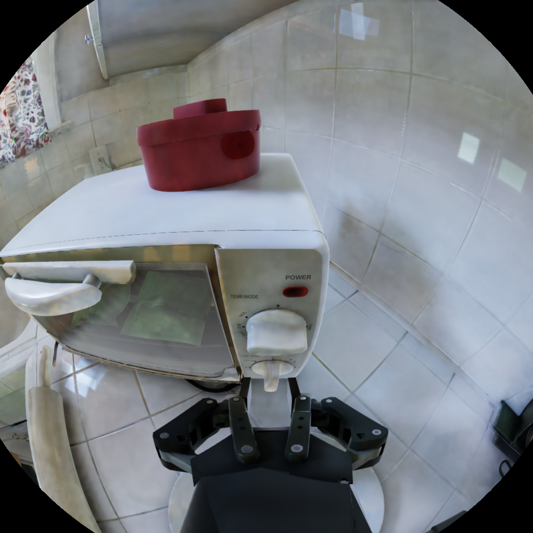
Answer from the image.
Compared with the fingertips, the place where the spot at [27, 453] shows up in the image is lower.
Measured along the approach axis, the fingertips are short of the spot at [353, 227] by 13 centimeters.
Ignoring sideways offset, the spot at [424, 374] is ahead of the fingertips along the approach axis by 4 centimeters.
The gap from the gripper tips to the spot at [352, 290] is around 23 centimeters.
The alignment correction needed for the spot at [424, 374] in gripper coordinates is 22 centimeters to the right and 4 centimeters down.
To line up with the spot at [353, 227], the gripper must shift right.
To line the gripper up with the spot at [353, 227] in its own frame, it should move 13 centimeters to the right and 18 centimeters up.
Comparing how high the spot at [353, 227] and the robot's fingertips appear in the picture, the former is higher.
